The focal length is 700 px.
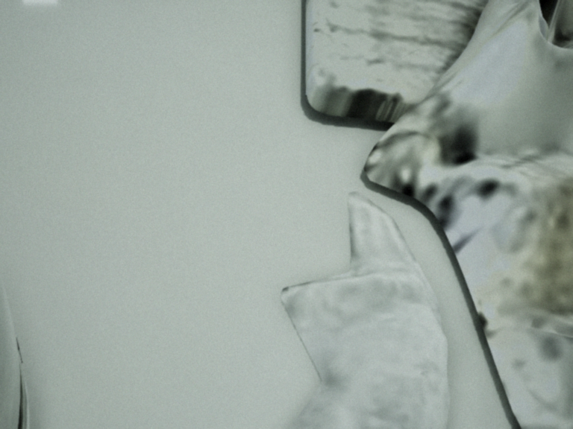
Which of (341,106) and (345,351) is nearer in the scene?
(345,351)

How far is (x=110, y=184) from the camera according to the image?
0.212 meters

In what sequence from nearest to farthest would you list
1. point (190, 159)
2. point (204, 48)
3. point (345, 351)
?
1. point (345, 351)
2. point (190, 159)
3. point (204, 48)

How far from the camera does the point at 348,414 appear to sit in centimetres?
17.1

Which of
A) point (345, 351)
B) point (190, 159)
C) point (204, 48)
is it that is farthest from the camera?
point (204, 48)

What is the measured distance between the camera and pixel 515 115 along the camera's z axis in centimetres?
23.1

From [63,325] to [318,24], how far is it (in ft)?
0.466

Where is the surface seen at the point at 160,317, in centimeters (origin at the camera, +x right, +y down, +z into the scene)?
(-3.4, 2.8, 18.9)

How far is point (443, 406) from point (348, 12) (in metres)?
0.150

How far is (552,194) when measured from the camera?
210mm

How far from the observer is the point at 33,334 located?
0.178 metres

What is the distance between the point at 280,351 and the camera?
19.0 centimetres

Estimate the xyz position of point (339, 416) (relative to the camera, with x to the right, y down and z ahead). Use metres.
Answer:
(0.013, 0.049, 0.170)

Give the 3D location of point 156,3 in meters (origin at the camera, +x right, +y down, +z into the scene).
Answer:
(-0.050, -0.081, 0.267)

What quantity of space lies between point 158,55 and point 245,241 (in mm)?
84

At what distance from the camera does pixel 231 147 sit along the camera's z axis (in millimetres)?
231

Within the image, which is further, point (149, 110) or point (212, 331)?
point (149, 110)

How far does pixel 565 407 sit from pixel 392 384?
0.170 ft

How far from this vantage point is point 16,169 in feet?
0.681

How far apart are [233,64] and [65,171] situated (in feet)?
0.254

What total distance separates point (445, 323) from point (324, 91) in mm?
87

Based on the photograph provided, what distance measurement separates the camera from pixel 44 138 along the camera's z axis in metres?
0.217

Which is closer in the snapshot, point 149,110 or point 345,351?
point 345,351
